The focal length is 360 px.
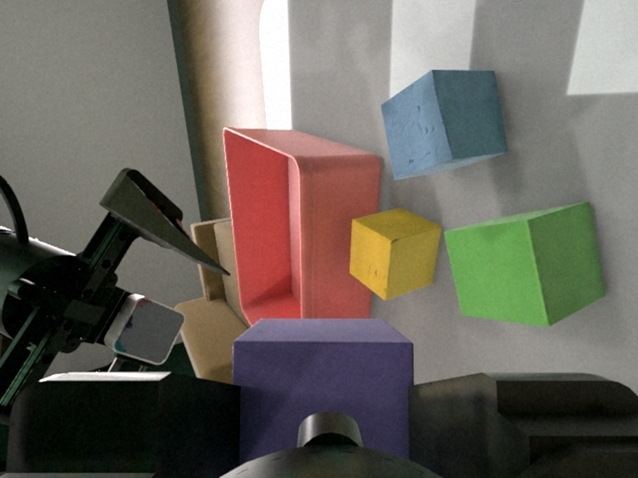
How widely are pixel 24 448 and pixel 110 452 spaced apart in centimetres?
1.7

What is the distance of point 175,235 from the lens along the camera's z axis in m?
0.204

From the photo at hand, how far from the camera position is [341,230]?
384 mm

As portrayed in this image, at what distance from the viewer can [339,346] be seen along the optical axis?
118mm

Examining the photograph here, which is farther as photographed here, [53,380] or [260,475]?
[53,380]

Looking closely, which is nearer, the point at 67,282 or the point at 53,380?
the point at 53,380

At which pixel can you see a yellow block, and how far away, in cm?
[404, 244], 31.1 cm

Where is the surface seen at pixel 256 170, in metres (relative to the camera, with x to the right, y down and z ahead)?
(-0.099, -0.108, 0.573)

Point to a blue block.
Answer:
[419, 139]

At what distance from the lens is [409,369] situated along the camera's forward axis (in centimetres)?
11.8

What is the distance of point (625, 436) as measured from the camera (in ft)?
0.199

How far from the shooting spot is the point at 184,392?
0.083 m

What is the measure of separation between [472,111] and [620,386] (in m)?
0.211

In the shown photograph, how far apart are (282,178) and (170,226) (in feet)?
1.324

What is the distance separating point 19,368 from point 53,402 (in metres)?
0.183

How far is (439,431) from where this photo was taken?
96mm

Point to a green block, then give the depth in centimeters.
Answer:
[544, 253], 19.8 centimeters

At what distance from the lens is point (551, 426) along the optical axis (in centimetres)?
6.5

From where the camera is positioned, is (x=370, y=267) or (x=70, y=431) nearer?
(x=70, y=431)

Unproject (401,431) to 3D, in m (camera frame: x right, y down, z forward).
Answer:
(0.026, 0.062, 0.116)
